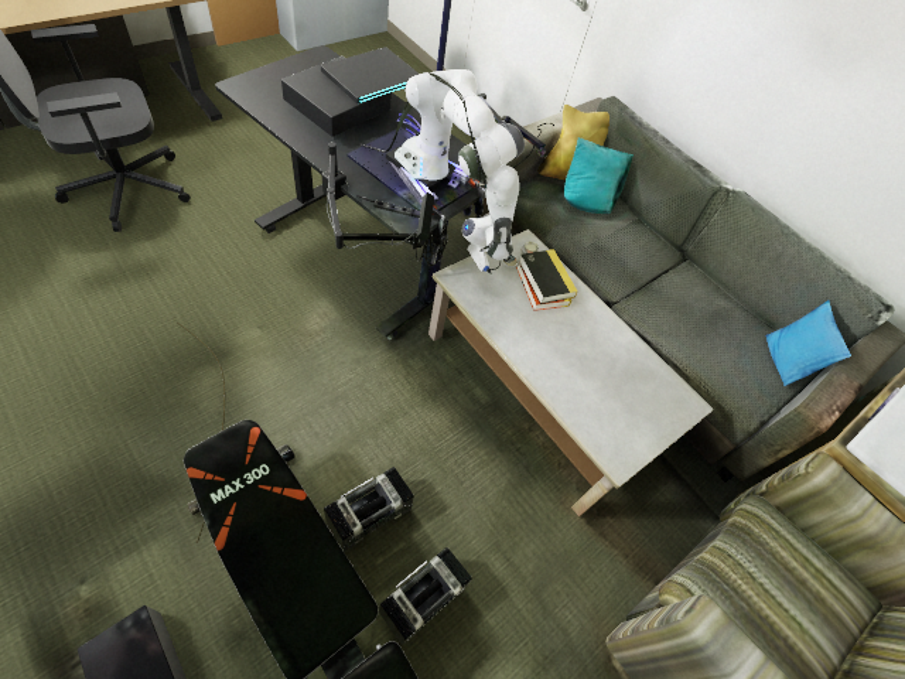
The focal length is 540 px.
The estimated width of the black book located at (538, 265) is 16 cm.
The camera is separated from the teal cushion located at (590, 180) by 258 cm.
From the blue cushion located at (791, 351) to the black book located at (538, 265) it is 109 cm.
